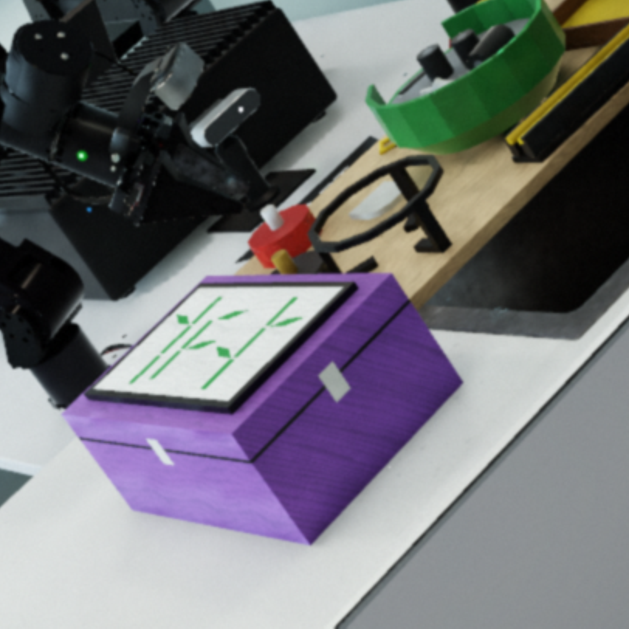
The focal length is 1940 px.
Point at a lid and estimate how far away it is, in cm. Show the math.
Location: (278, 234)
Opposite edges: (248, 241), (303, 204)
Span in pixels = sqrt((303 - 248)^2 + (241 - 204)^2) = 66 px
Physical span ≈ 5.6 cm
Depth = focal length * physical span / span in pixels = 1940 * 5.6 / 66 = 164.6 cm
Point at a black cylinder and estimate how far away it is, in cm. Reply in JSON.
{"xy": [436, 68], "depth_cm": 158.4}
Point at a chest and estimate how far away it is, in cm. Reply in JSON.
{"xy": [248, 456], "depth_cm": 118.1}
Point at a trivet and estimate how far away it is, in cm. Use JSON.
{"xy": [423, 217], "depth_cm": 141.0}
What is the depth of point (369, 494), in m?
1.21
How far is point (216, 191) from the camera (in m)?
1.58
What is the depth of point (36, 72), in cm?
152.3
